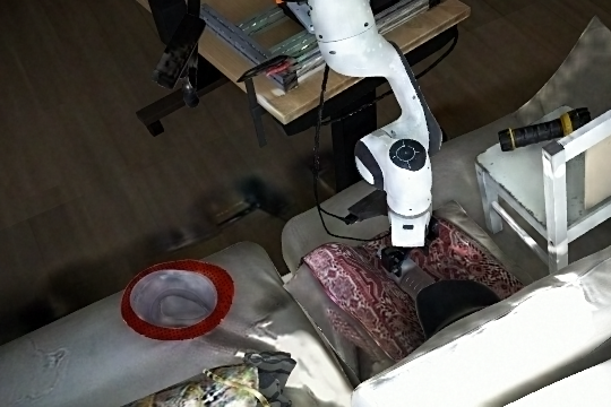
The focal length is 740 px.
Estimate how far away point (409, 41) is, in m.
1.823
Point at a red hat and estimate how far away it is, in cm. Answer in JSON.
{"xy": [171, 295], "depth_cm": 172.8}
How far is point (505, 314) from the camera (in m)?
1.283
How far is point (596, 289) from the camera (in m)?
1.310
